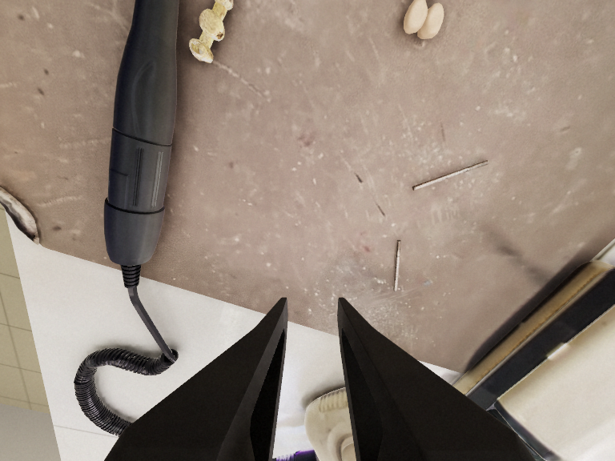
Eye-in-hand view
Which is the more faraway one, the thin rod at (468, 168) or the coiled black handpiece cord at (82, 376)?
1. the thin rod 2. the coiled black handpiece cord
Answer:
2.
How far away does the black rotary handpiece at (141, 116) sit from the point where this was shot?
1. 191mm 2. 660mm 3. 103mm 4. 355mm
Answer:
3.
depth from camera for pixel (368, 191)
1. 197mm 2. 138mm
Answer:
2.
